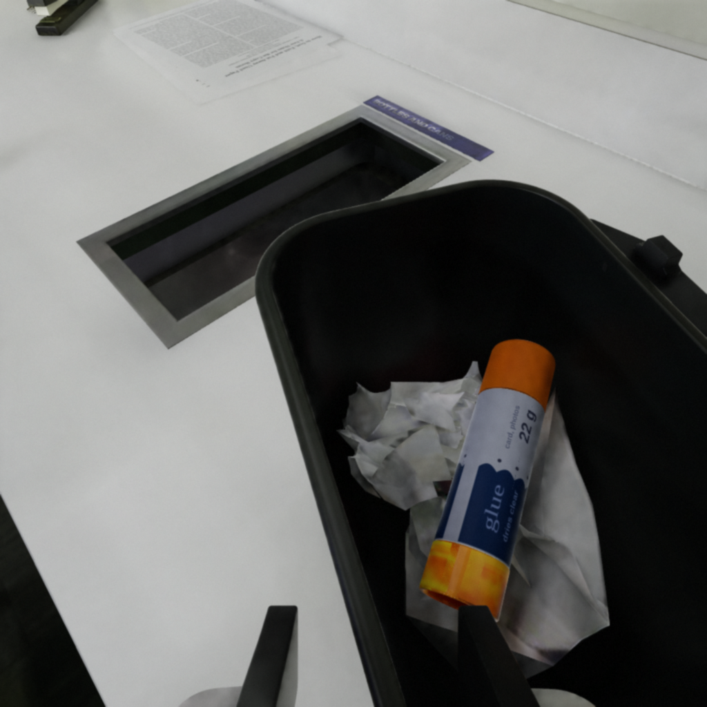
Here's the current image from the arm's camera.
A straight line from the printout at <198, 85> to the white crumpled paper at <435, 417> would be 57.8 cm long.
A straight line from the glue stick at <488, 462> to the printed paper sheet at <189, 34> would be 78.3 cm long.
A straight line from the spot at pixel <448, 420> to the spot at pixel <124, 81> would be 64.9 cm long.
